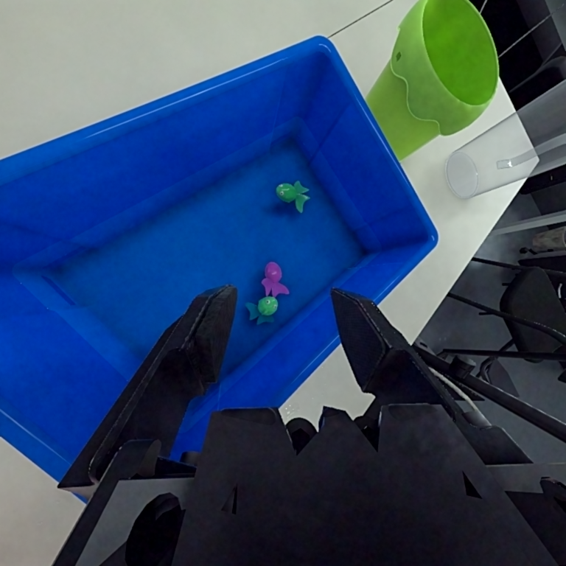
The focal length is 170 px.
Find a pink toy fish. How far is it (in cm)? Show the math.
Pixel: (275, 272)
Endpoints: (267, 264), (277, 293)
Size in pixels = sqrt((277 - 267)**2 + (293 - 264)**2) = 31 px
Real size ~ 3.0 cm
Depth = focal length * real size / size in pixels = 170 * 3.0 / 31 = 16.5 cm
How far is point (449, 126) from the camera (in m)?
0.17
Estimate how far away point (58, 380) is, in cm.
9.7
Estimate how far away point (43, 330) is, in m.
0.11
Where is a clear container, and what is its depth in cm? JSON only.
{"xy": [532, 144], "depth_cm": 20.5}
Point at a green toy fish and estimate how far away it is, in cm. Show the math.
Pixel: (291, 192)
Endpoints: (280, 184), (305, 200)
Size in pixels = sqrt((305 - 280)**2 + (200 - 184)**2) = 30 px
Real size ~ 3.2 cm
Depth = focal length * real size / size in pixels = 170 * 3.2 / 30 = 18.1 cm
